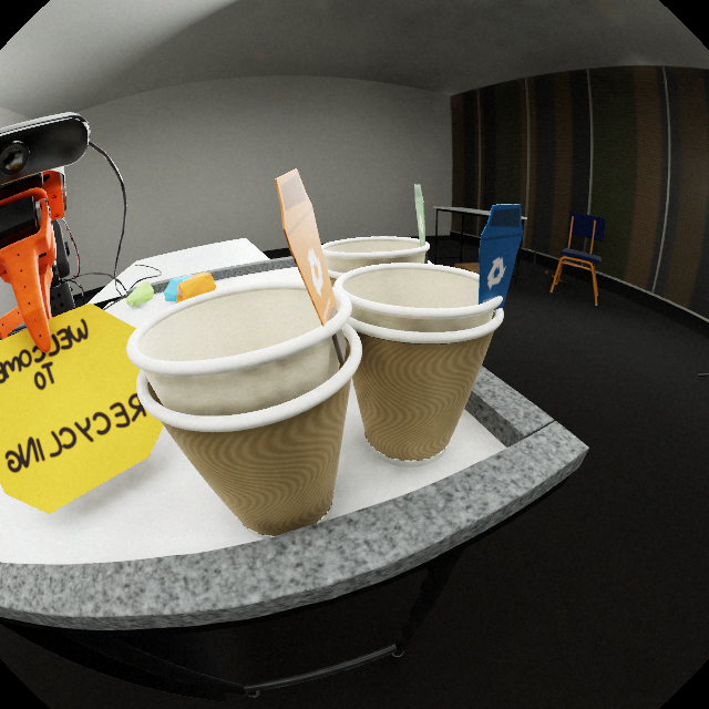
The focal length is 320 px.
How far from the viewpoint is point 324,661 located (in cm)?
49.9

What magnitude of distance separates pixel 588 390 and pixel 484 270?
1.743 m

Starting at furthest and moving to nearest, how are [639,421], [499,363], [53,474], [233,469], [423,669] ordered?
[499,363]
[639,421]
[423,669]
[53,474]
[233,469]

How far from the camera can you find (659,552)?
557 millimetres

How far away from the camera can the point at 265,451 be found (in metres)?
0.088

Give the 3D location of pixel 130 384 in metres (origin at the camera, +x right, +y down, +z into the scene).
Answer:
(-0.133, 0.018, 0.158)

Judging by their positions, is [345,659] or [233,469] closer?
[233,469]

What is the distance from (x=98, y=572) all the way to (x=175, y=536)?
4.7cm

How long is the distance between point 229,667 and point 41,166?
3.036ft

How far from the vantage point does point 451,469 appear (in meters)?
0.169

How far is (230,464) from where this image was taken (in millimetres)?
90

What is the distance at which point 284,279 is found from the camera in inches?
21.13

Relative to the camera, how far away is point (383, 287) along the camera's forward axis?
183 mm

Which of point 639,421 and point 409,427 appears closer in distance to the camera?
point 409,427

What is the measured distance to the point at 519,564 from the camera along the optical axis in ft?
2.253

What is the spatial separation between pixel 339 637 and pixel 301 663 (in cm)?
11.4

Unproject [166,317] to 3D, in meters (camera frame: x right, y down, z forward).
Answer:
(-0.077, -0.015, 0.116)
